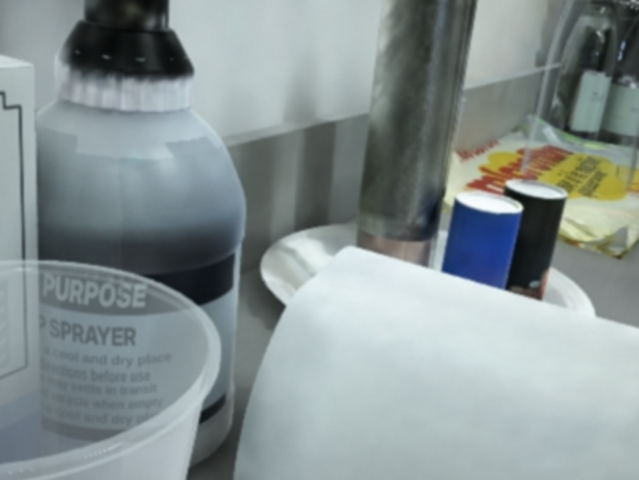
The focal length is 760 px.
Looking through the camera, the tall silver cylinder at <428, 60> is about 42 centimeters away.
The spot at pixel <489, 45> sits 98 centimeters from the camera.
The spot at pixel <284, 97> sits 57 centimeters from the camera.
